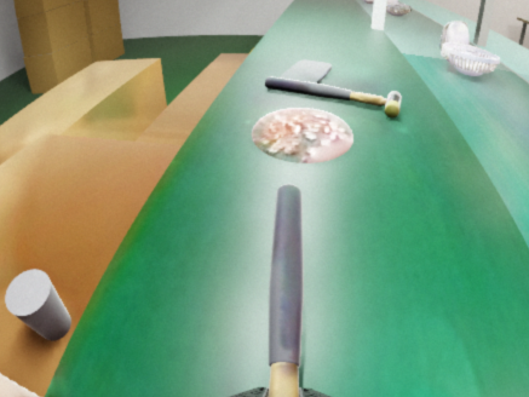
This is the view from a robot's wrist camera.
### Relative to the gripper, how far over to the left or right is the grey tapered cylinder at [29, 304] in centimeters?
left: 29.5 centimeters

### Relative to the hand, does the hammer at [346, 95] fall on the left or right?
right

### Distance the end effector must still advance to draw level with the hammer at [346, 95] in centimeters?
around 33.8 centimeters

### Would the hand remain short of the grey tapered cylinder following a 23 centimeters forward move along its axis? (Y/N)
N

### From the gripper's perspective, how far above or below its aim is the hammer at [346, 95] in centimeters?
up: 27.6 centimeters

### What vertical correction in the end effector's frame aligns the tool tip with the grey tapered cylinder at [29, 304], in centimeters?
down: 2.4 centimeters

